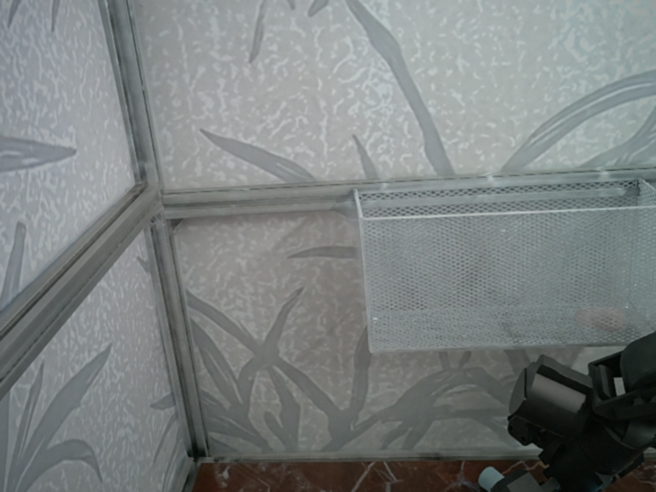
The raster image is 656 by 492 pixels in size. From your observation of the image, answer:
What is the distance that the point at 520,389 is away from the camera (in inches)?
28.01

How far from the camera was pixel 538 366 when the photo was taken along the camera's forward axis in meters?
0.692

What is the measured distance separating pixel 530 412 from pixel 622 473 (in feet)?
0.610

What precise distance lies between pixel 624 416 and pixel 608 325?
204mm

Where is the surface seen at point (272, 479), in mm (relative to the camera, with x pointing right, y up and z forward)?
(-73, -308, 950)

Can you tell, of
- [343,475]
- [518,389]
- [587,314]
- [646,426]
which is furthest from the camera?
[343,475]

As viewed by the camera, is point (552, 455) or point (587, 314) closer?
point (552, 455)

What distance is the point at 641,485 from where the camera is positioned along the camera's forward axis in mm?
892

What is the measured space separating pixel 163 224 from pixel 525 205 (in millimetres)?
447

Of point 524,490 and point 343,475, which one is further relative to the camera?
point 343,475

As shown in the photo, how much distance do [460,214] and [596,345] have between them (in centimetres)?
22.8

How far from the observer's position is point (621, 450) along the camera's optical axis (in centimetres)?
67.9

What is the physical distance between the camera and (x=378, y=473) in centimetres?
94.6

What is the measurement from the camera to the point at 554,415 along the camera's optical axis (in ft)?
2.243

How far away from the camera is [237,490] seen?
0.936 meters

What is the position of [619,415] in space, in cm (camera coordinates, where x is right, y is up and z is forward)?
(26.2, -15.2, 64.9)

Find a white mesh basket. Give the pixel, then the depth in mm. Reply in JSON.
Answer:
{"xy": [373, 336], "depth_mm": 849}

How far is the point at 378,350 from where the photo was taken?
0.852m
